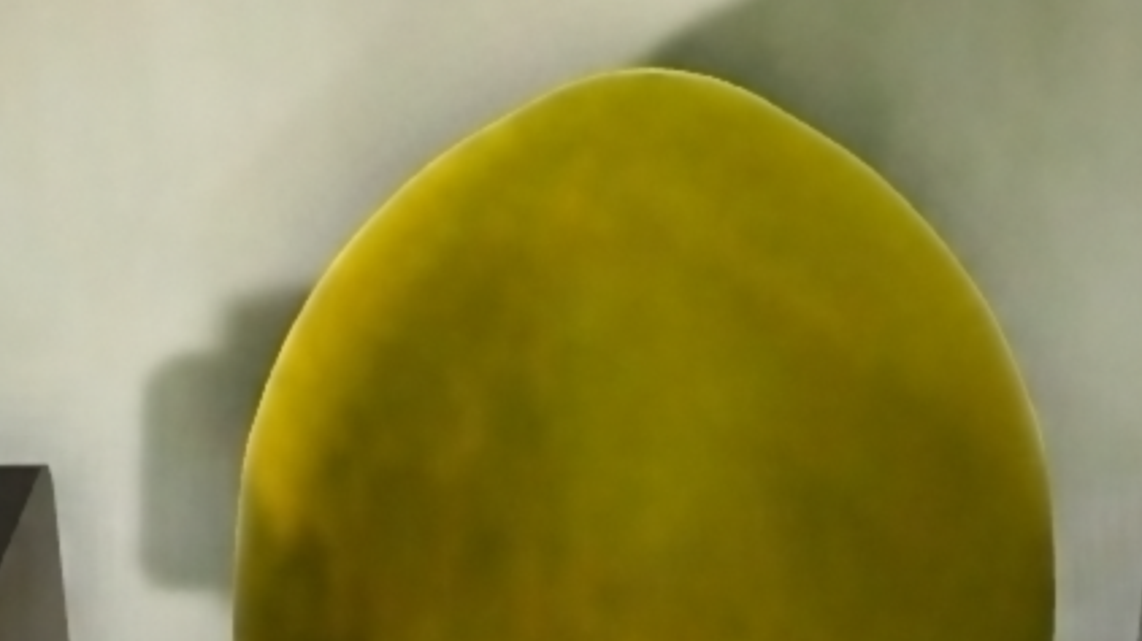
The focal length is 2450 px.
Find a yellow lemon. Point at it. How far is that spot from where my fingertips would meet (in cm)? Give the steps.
Where the fingertips would meet: at (606, 495), depth ≈ 20.9 cm
Yellow lemon: at (631, 428), depth ≈ 15.7 cm
Forward = object depth - fingertip depth = 15.7 - 20.9 = -5.2 cm
Right of the fingertips ≈ 0.1 cm
Down from the fingertips ≈ -0.7 cm
Total distance = √(forward² + right² + down²) = √((-5.2)² + 0.1² + (-0.7)²) = 5.2 cm
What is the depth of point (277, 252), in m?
0.207
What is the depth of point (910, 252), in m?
0.170
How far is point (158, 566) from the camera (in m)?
0.214
